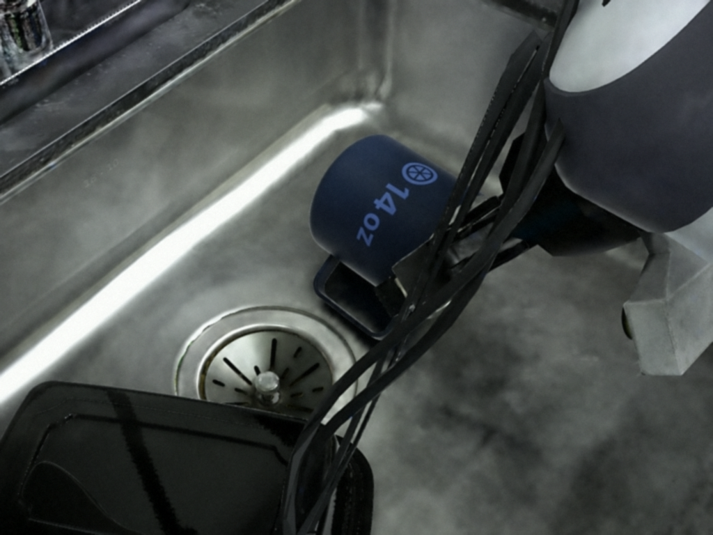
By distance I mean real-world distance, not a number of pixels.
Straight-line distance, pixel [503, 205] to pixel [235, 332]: 35.0 cm.
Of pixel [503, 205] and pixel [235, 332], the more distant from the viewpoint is pixel [235, 332].
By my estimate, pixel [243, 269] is 68.4 cm from the camera.
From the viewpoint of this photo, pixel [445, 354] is 64.0 cm away.
